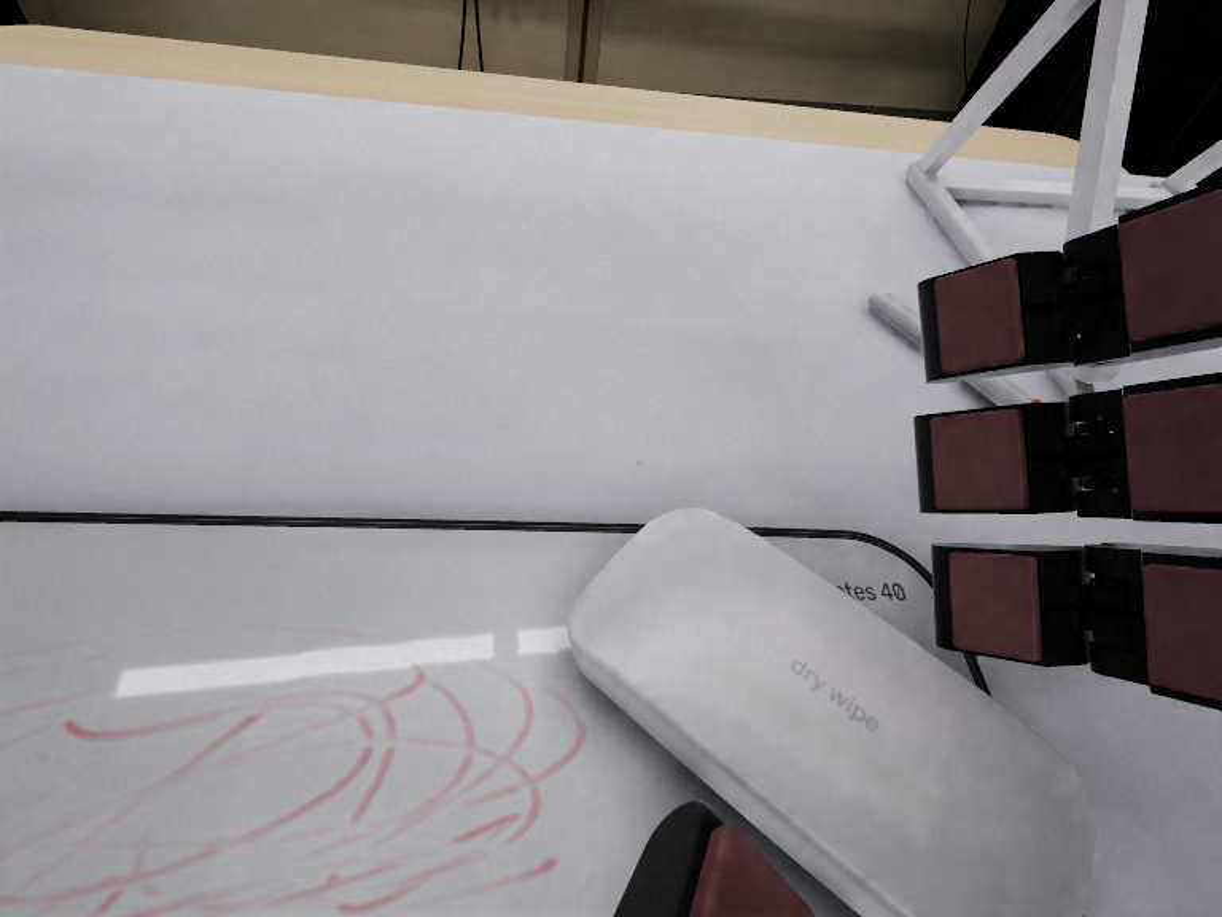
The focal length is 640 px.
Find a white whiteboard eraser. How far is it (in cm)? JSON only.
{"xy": [957, 828], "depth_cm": 13.4}
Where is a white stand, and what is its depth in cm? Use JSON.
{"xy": [1113, 77], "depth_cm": 25.4}
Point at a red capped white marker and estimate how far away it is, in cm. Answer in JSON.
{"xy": [907, 327], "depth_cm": 28.4}
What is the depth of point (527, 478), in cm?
21.7
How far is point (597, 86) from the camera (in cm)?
46.0
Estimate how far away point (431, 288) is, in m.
0.270
